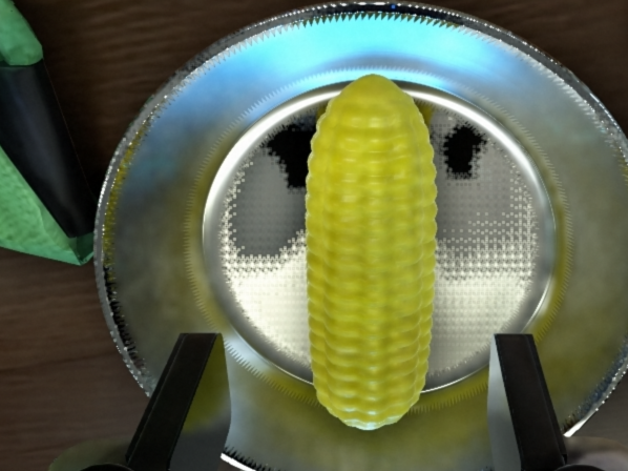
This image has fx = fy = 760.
Q1. End effector frame, image vertical: up or down toward the yellow corn cob?
A1. Up

Q2. Find the gripper-frame vertical offset from the pointing axis to the point at (586, 395).
A2. Down: 1.5 inches

Q3. if the hand moves 0.48 inches straight ahead, does it still fall short of the yellow corn cob
A3. Yep

Q4. How far off is the point at (586, 395) from whoever took this picture?
A4. 8.0 inches

Q5. Side offset from my fingertips to the point at (586, 395)?
A5. Right: 2.3 inches

